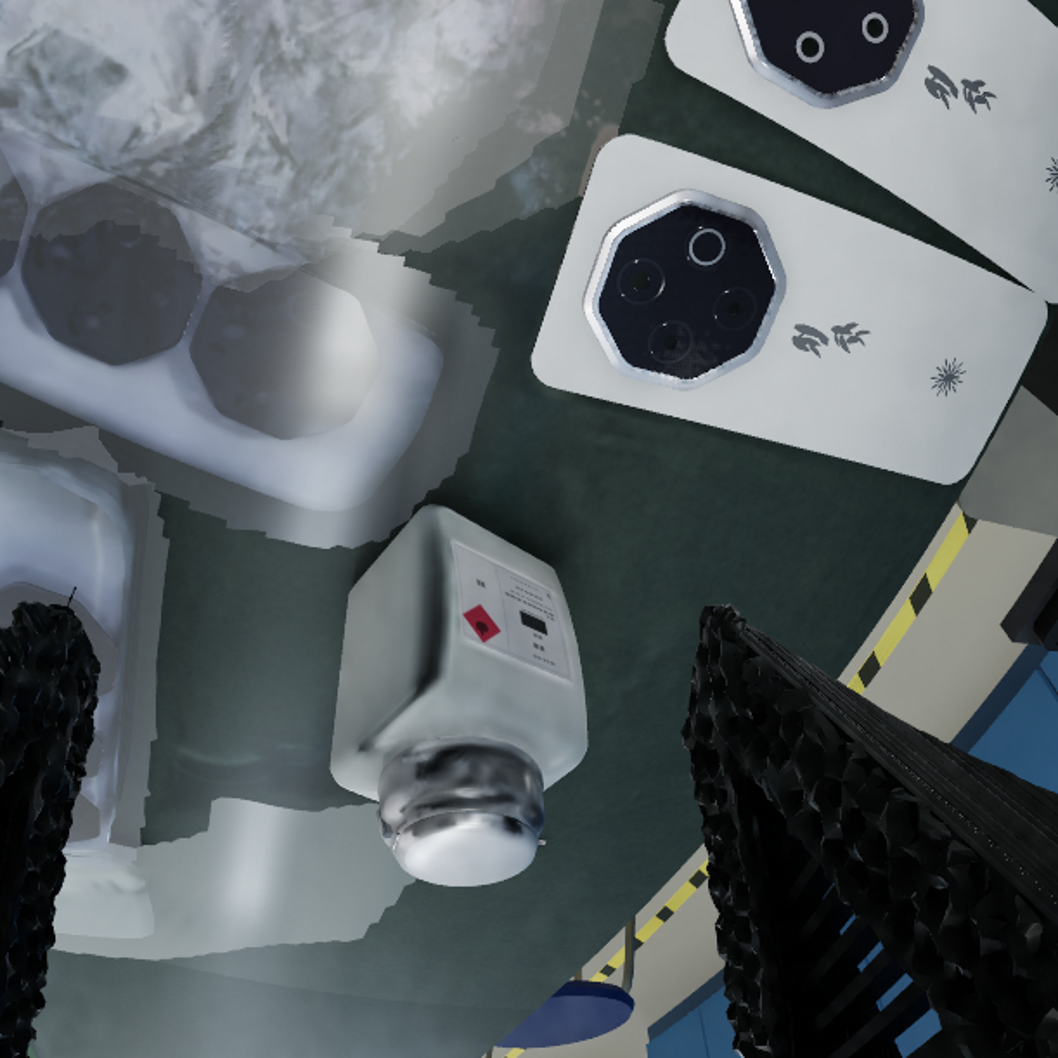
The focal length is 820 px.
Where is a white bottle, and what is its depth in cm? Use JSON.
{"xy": [449, 580], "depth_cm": 21.5}
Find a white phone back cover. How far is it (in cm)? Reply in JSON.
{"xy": [951, 115], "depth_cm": 19.1}
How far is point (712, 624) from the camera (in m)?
0.09
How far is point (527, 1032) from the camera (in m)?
1.18
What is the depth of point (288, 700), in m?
0.30
